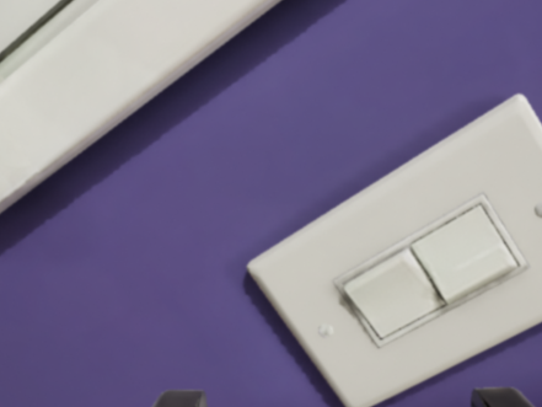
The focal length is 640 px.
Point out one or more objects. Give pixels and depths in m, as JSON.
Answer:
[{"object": "light switch", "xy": [322, 253], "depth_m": 0.251}]

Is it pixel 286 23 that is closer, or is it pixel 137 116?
pixel 286 23

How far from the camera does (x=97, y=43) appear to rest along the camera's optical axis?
23.8 cm

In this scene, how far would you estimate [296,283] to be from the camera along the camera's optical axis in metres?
0.257

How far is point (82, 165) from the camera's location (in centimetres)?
27.4

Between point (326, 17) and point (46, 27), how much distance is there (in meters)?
0.113

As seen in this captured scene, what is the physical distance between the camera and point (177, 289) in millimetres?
280

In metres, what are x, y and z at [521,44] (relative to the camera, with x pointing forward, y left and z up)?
(0.224, -0.090, 0.057)

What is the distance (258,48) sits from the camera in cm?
24.5

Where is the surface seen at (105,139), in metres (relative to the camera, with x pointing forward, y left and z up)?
(0.269, 0.068, 0.026)

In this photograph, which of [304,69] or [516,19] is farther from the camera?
[304,69]

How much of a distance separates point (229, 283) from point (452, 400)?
0.107 meters

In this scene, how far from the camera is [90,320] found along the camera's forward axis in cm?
29.3

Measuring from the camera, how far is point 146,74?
0.777 ft

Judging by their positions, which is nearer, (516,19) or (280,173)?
(516,19)

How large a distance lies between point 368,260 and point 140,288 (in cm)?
10.3

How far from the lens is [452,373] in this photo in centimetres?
26.2

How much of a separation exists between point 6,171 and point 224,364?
12.2 centimetres
